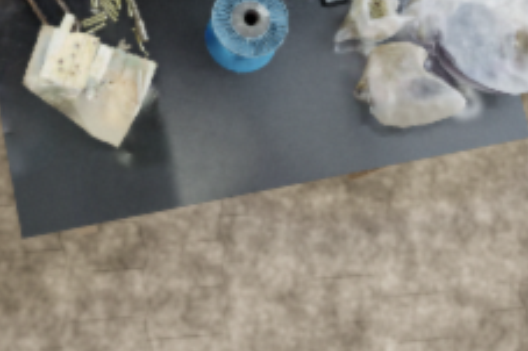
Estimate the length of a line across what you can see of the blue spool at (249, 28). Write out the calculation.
Physical span ≈ 12.0 cm
Endpoints: (212, 16), (283, 40)
Span in pixels = √((283 - 212)² + (40 - 16)²) = 75 px
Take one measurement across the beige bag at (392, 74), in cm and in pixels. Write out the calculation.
Physical span ≈ 16.2 cm
Endpoints: (372, 48), (431, 122)
Span in pixels = √((431 - 372)² + (122 - 48)²) = 95 px
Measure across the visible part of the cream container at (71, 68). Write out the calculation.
Physical span ≈ 19.3 cm
Endpoints: (35, 48), (139, 107)
Span in pixels = √((139 - 35)² + (107 - 48)²) = 120 px
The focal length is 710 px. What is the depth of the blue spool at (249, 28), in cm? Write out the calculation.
Depth = focal length · physical span / span in pixels = 710 · 12.0 / 75 = 113.6 cm
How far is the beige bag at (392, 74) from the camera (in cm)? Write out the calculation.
Depth = focal length · physical span / span in pixels = 710 · 16.2 / 95 = 121.1 cm
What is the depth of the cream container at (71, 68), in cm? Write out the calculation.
Depth = focal length · physical span / span in pixels = 710 · 19.3 / 120 = 114.2 cm
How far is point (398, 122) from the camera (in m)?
1.208
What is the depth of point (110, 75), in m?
1.133
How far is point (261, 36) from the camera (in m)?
1.135
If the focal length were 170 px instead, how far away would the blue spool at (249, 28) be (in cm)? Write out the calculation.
Depth = focal length · physical span / span in pixels = 170 · 12.0 / 75 = 27.2 cm
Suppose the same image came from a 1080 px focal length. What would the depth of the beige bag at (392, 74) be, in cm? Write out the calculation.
Depth = focal length · physical span / span in pixels = 1080 · 16.2 / 95 = 184.2 cm
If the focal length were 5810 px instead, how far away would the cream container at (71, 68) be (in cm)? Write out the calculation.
Depth = focal length · physical span / span in pixels = 5810 · 19.3 / 120 = 934.4 cm
